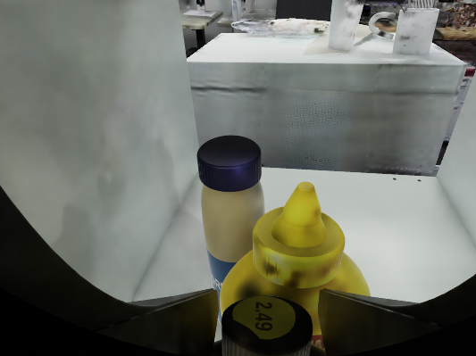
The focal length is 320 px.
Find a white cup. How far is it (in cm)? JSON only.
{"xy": [343, 37], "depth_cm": 63.3}
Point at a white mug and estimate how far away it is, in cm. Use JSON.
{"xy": [415, 24], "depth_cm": 57.5}
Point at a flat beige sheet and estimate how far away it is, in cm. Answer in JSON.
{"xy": [323, 48], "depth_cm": 65.6}
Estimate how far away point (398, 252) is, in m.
0.335
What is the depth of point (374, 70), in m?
0.561
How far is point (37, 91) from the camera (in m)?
0.172
